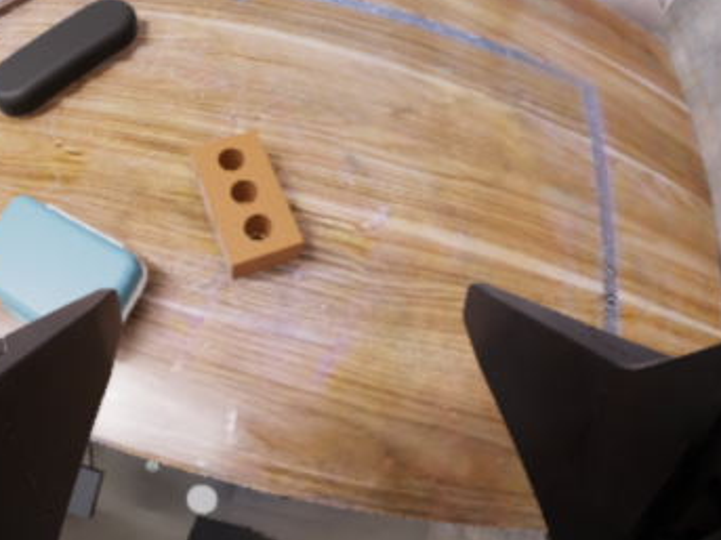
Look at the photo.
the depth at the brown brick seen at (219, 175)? 31.5 centimetres.
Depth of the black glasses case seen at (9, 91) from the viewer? 29.5 centimetres.
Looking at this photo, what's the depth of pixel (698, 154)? 54.5 centimetres.
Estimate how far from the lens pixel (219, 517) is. 100.5 centimetres.
